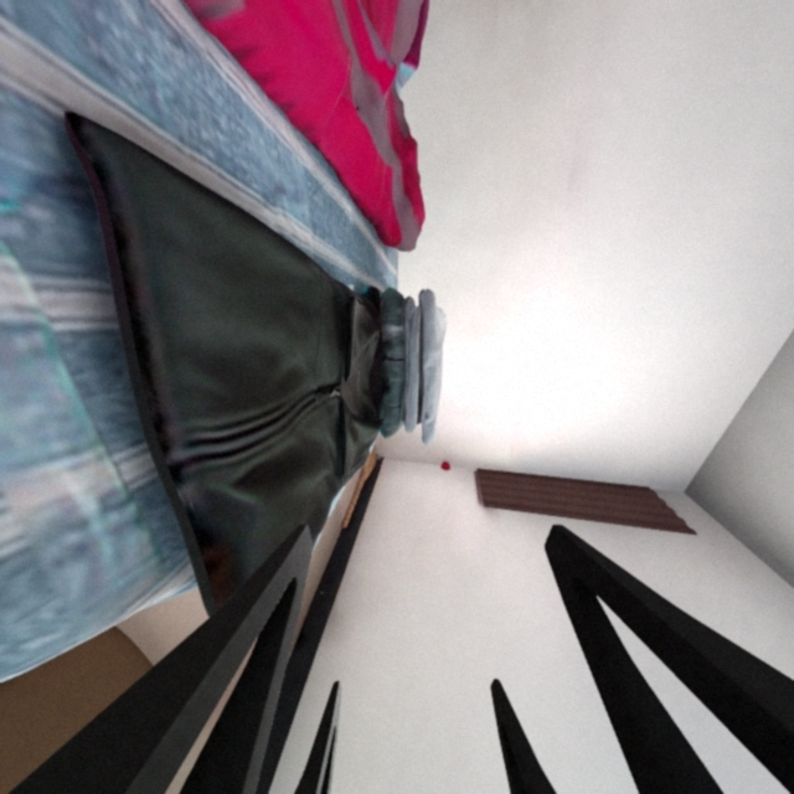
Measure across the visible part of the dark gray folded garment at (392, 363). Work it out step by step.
Real span ≈ 26.1 cm
Opposite edges: (392, 435), (393, 287)
Span in the image = sqrt((393 - 392)^2 + (435 - 287)^2) = 148 px
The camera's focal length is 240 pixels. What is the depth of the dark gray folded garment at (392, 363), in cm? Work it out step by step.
Distance from the camera = focal length * real span / span in the image = 240 * 26.1 / 148 = 42.3 cm
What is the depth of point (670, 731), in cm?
6.0
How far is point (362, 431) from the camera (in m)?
0.36
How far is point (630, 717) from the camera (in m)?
0.06
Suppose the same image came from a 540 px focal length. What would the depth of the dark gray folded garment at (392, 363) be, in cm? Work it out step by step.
Distance from the camera = focal length * real span / span in the image = 540 * 26.1 / 148 = 95.2 cm
